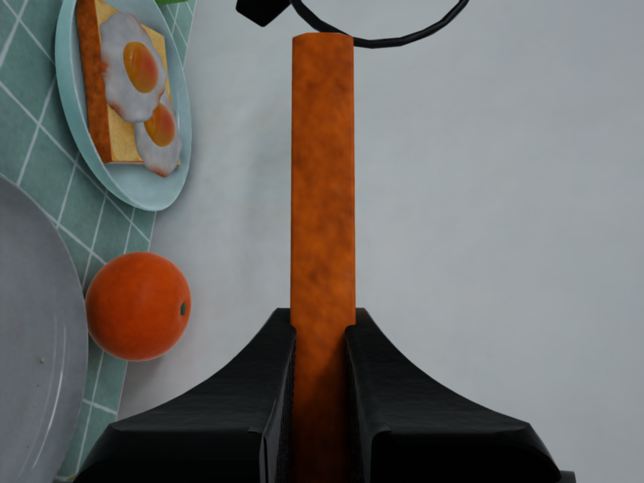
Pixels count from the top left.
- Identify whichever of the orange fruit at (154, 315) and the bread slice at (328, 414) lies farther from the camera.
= orange fruit
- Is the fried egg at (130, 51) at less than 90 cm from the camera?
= yes
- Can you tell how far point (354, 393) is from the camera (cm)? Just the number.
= 10.4
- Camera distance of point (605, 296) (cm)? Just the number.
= 37.5
